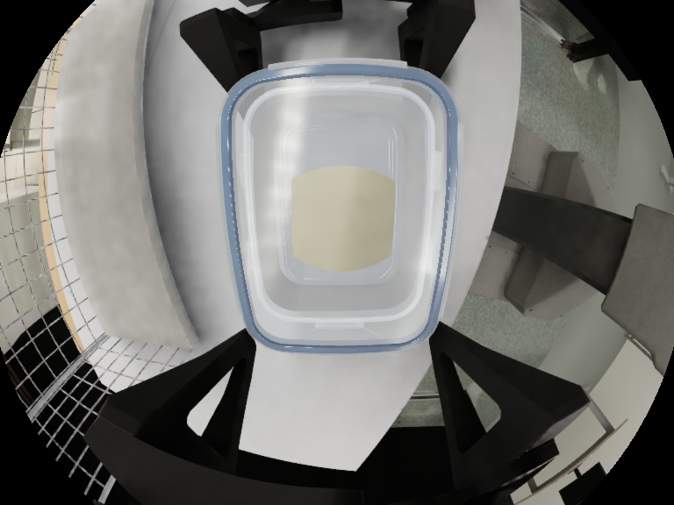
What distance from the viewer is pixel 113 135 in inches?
4.45

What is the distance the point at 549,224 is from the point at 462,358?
0.45 metres

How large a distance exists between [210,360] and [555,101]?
1.34 meters

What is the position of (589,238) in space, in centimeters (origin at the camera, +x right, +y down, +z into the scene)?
(40.5, -2.3, 23.4)

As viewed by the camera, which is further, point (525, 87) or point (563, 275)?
point (525, 87)

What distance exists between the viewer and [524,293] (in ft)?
1.67

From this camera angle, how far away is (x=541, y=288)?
0.46 meters

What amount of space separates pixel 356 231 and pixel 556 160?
72.7cm

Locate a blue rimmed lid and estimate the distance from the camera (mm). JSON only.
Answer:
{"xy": [317, 156], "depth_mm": 77}

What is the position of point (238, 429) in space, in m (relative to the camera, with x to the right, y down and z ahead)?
(-0.043, 0.078, 0.080)

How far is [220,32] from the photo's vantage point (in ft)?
0.20

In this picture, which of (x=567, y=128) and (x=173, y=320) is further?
(x=567, y=128)

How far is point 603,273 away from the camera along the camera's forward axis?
7.78 inches

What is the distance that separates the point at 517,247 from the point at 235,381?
2.413 ft

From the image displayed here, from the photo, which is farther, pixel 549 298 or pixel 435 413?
pixel 435 413

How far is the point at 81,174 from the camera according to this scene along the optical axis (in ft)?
0.40

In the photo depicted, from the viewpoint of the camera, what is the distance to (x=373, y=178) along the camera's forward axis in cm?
7.9

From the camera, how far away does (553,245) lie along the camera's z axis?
31.6cm
